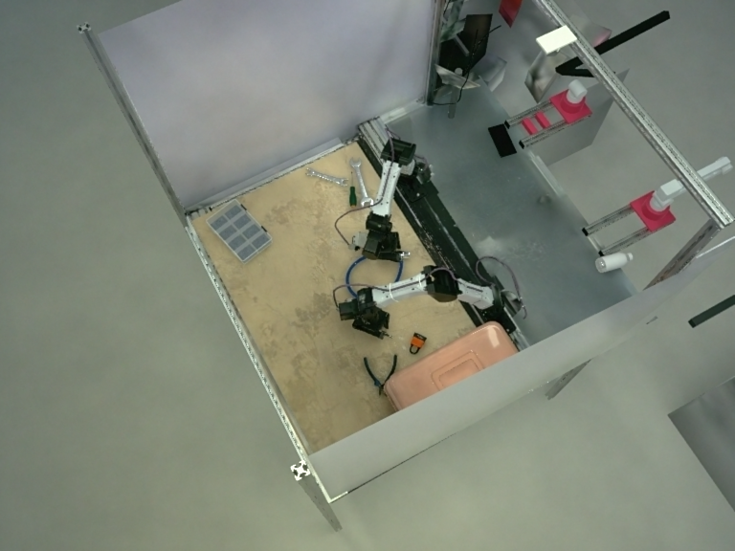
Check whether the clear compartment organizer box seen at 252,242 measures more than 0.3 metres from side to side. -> no
